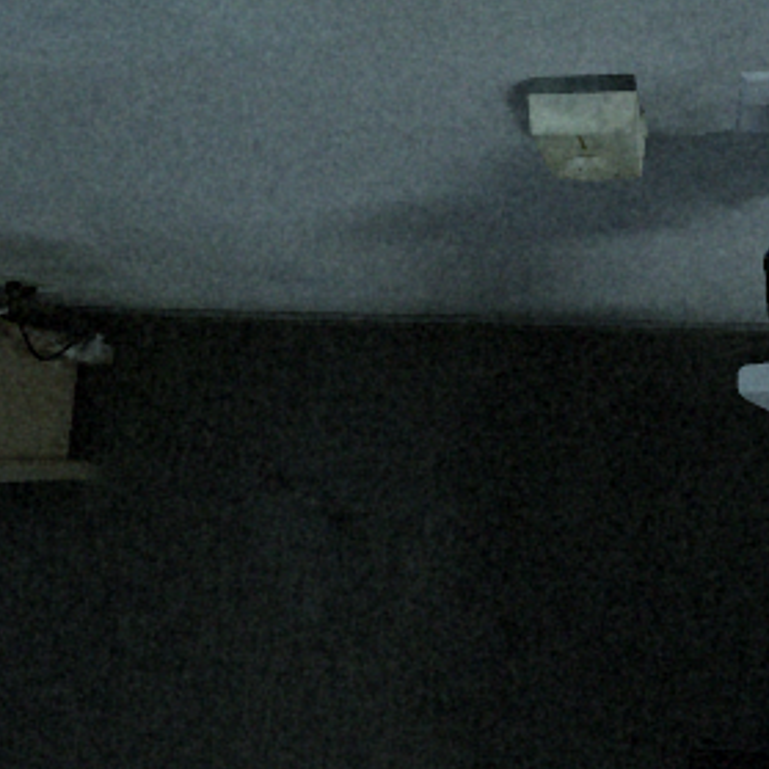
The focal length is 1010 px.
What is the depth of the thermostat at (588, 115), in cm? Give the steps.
Actual span ≈ 5.9 cm
Opposite edges: (588, 74), (588, 156)
Span in pixels = 156 - 74 = 82 px
Depth = focal length · actual span / span in pixels = 1010 · 5.9 / 82 = 72.7 cm
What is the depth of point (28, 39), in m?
0.69
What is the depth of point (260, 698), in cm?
199.1
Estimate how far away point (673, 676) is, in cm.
180.9
